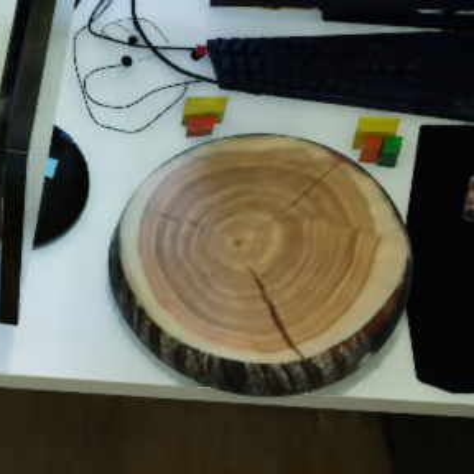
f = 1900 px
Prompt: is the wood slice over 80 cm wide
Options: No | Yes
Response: No

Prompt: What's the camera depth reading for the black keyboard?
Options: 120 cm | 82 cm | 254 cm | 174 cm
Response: 254 cm

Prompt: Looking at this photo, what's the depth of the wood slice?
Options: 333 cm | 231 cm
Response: 231 cm

